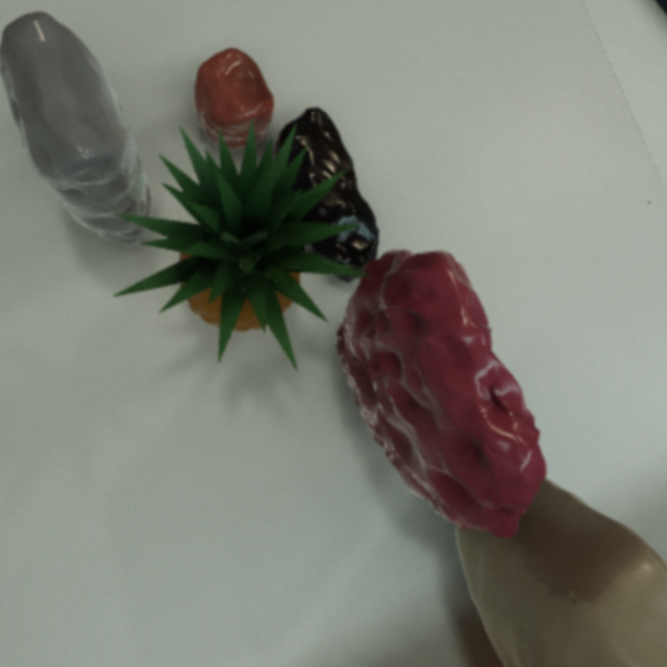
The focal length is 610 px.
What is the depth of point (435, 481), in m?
0.305
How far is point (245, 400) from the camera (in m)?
0.434
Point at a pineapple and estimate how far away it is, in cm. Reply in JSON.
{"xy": [266, 264], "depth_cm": 28.3}
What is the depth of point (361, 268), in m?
0.426
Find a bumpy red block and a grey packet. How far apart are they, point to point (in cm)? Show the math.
Bumpy red block: at (438, 405), depth ≈ 27.6 cm
Grey packet: at (59, 78), depth ≈ 27.5 cm
Offset in the image plane ≈ 22.7 cm
Depth offset = 27.6 − 27.5 = 0.1 cm
Straight-line distance = √(offset in the image plane² + depth offset²) = √(22.7² + 0.1²) = 22.7 cm
